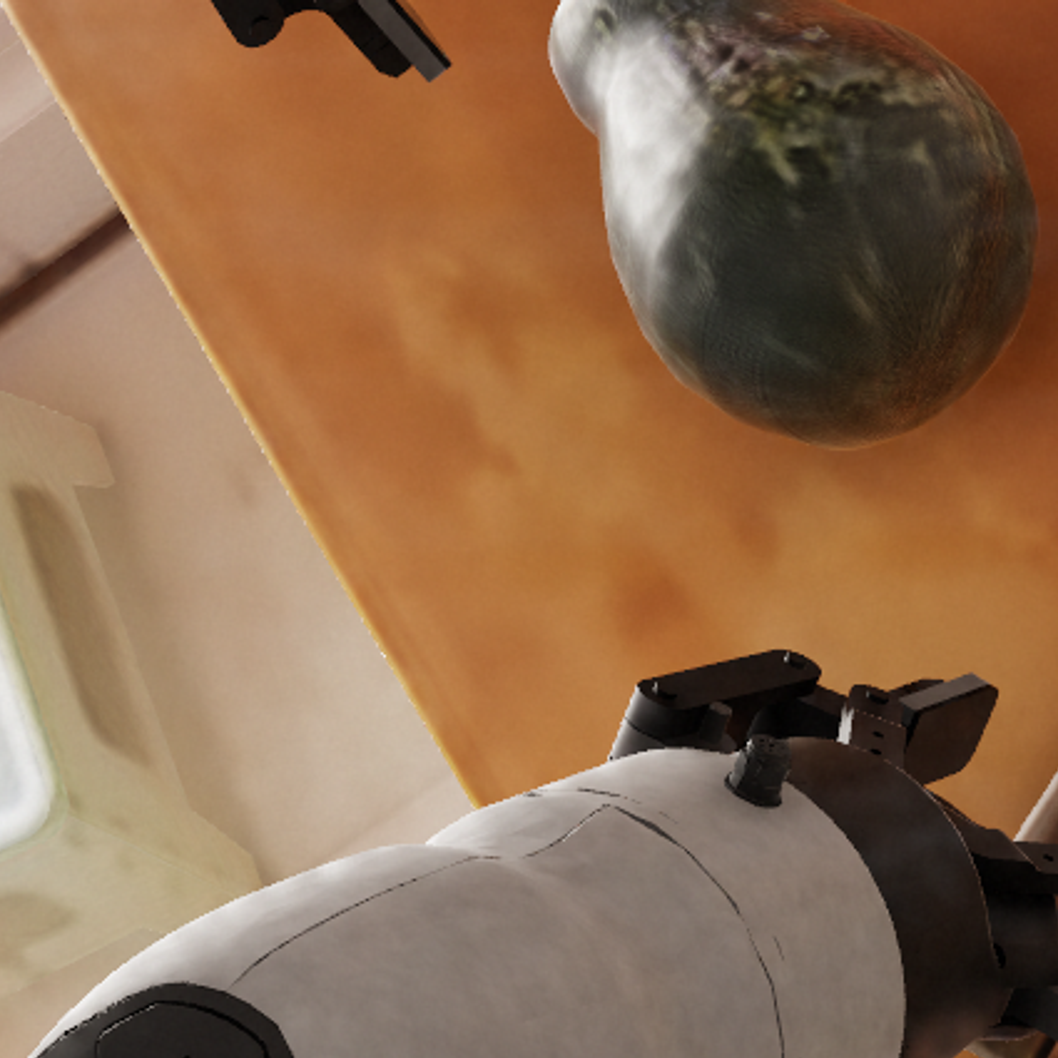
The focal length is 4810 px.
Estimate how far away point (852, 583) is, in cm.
113.7
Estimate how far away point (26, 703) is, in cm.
190.8
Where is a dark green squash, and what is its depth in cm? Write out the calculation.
Location: (860, 160)
Edges: (612, 256), (1012, 131)
Size in pixels = sqrt((1012 - 612)^2 + (256 - 131)^2) = 419 px
Physical size ≈ 9.5 cm
Depth = focal length * physical size / size in pixels = 4810 * 9.5 / 419 = 109.1 cm
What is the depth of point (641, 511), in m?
1.156
